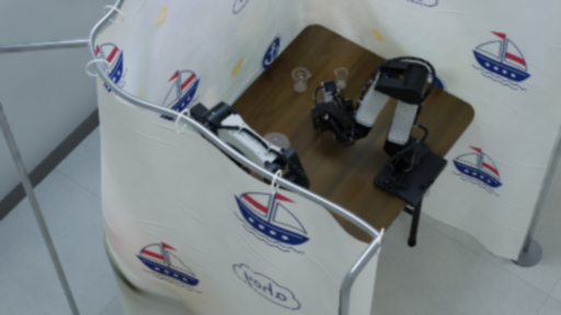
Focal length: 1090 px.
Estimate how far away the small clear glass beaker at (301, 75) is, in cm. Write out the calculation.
True span ≈ 7.2 cm
Edges: (301, 67), (301, 91)
Apparent span = 91 − 67 = 24 px
Distance = focal length × true span / apparent span = 1090 × 7.2 / 24 = 327.0 cm
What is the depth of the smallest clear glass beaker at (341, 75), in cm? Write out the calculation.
True span ≈ 6.3 cm
Edges: (341, 67), (341, 88)
Apparent span = 88 − 67 = 21 px
Distance = focal length × true span / apparent span = 1090 × 6.3 / 21 = 327.0 cm
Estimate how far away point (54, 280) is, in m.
3.768
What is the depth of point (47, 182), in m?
4.005
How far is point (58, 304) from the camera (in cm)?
371.5
